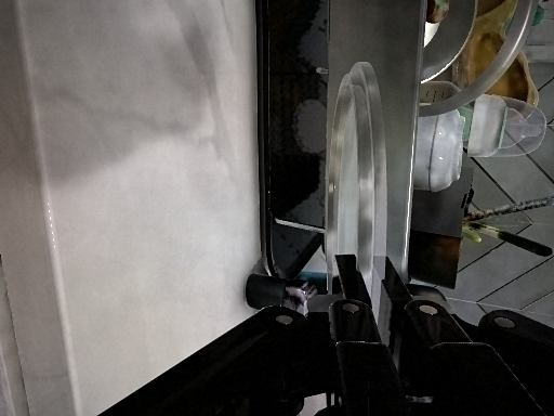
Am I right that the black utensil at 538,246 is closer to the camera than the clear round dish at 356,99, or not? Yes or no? no
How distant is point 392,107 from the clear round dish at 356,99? About 155 millimetres, straight-line.
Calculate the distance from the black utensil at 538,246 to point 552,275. ~430 millimetres
